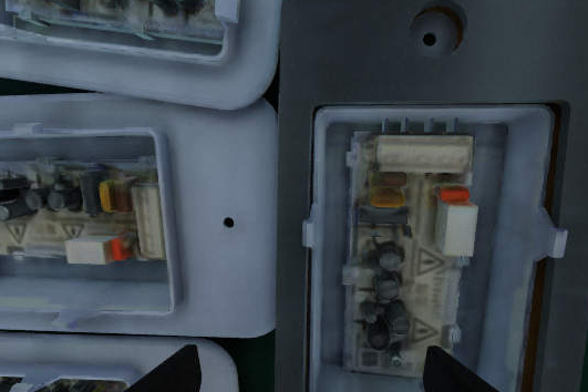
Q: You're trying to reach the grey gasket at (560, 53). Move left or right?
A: Confirmed: right.
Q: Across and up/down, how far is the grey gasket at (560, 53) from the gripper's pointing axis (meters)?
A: It's 0.070 meters right and 0.085 meters up in the gripper's frame.
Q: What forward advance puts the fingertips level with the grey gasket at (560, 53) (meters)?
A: Around 0.031 meters forward.
